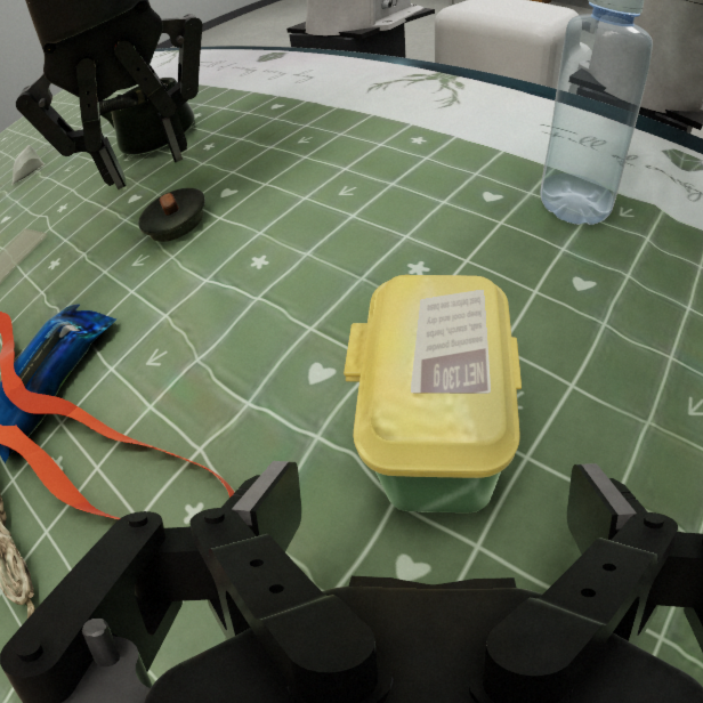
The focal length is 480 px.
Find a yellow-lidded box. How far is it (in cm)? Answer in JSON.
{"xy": [447, 325], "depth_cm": 18.1}
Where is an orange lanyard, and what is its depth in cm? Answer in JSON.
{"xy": [10, 382], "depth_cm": 22.5}
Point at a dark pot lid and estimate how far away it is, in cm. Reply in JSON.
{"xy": [160, 226], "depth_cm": 32.0}
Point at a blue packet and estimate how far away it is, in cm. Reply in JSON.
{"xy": [38, 358], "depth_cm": 24.0}
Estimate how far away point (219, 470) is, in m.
0.225
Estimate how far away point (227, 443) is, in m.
0.234
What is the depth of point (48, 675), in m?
0.046
